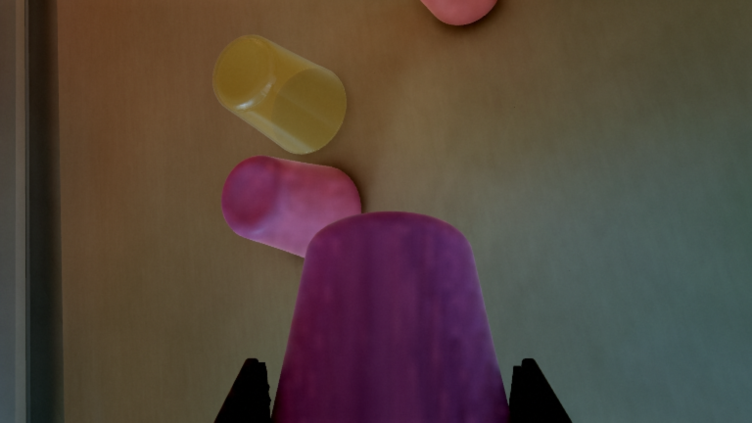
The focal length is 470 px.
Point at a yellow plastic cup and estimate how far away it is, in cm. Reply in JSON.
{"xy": [290, 92], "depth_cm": 32.1}
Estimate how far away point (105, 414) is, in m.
0.440
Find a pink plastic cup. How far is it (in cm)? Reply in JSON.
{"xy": [268, 215], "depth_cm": 28.6}
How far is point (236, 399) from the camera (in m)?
0.123
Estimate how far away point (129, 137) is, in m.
0.480
